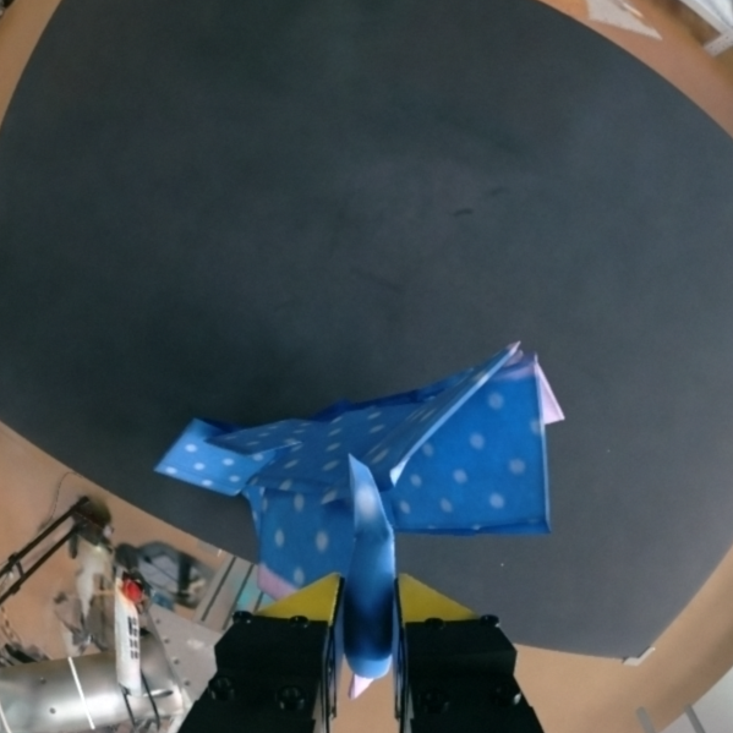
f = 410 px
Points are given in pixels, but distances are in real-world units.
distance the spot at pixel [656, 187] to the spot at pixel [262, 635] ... 44.9 centimetres
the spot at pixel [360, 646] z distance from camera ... 8.2 centimetres
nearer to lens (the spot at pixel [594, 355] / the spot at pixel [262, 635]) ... the spot at pixel [262, 635]
